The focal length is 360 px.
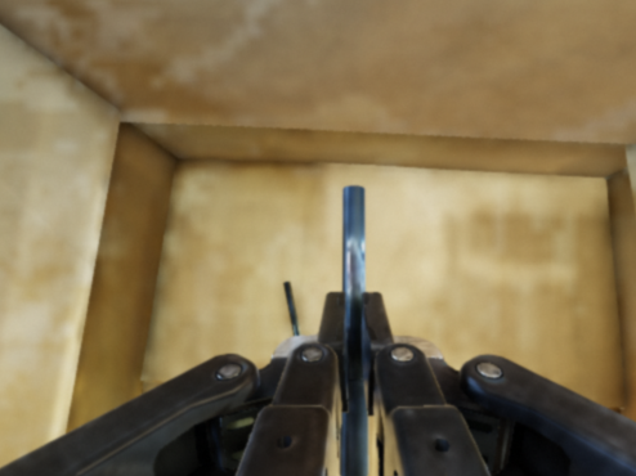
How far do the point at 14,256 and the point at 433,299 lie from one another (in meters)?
0.23

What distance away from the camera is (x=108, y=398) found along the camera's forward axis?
22.9 cm

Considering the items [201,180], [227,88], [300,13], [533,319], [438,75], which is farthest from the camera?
[201,180]

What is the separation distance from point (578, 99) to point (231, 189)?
226 millimetres

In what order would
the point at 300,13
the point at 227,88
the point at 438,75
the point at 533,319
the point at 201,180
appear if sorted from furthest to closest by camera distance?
the point at 201,180
the point at 533,319
the point at 227,88
the point at 438,75
the point at 300,13

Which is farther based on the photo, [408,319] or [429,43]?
[408,319]

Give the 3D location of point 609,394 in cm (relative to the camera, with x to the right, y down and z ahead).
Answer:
(20.6, 11.1, 23.1)

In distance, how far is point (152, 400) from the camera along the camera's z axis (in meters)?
0.07

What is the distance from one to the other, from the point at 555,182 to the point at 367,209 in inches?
5.83

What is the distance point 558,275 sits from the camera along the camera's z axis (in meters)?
0.25

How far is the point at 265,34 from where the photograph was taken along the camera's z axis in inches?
5.55

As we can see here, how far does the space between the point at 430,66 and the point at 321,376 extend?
5.23 inches

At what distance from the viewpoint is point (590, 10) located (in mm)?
115

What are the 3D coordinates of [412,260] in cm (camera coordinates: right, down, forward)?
(7.2, 1.7, 26.1)

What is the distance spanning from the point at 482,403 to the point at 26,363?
0.599ft

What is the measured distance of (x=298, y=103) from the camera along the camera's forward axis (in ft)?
0.60

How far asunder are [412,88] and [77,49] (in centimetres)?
14.3

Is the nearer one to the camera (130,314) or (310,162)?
(130,314)

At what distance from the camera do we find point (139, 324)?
256mm

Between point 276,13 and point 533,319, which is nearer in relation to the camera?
point 276,13

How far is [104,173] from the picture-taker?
0.653 feet

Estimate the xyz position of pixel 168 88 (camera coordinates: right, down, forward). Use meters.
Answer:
(-0.072, -0.072, 0.183)

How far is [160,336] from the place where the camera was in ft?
0.87
